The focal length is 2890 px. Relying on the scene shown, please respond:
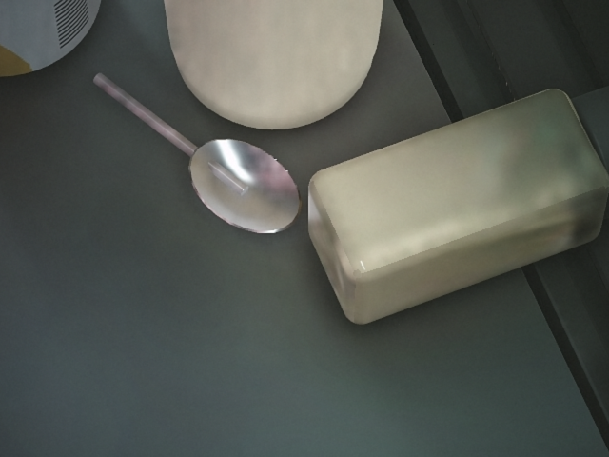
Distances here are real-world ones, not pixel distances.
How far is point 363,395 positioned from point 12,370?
111 mm

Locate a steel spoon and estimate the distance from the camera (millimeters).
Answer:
(254,180), 940 millimeters

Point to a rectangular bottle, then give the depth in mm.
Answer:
(507, 193), 894 mm

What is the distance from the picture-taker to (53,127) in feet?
3.117

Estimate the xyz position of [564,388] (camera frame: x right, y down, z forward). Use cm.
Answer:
(8.2, 5.0, 90.9)

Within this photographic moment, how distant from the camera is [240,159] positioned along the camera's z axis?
942mm

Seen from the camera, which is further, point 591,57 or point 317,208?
point 591,57

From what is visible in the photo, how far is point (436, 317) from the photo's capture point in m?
0.920

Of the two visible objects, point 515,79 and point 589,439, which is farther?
point 515,79

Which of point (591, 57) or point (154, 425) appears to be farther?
point (591, 57)

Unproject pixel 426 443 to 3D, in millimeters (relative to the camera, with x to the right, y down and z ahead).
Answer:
(38, 67, 901)

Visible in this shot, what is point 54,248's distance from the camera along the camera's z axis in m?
0.930

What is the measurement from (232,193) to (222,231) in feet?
0.045

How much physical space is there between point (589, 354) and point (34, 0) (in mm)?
208

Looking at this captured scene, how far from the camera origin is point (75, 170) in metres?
0.943

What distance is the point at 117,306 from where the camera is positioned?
92.1 cm

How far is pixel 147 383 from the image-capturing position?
909mm

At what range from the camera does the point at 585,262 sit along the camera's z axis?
36.95 inches

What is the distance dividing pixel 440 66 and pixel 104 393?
0.528 feet
